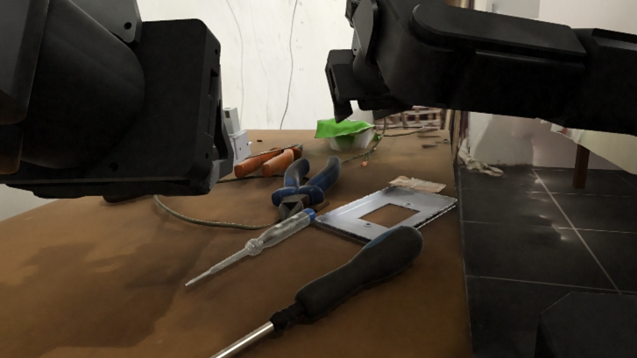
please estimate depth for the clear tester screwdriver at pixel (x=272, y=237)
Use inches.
About 12.0 in
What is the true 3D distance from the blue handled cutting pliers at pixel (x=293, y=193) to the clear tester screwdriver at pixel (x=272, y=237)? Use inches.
About 3.1 in
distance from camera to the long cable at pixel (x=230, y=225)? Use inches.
About 13.5 in
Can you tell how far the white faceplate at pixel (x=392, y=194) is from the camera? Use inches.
About 15.7 in
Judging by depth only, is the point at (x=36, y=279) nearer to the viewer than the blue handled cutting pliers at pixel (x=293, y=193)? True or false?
True
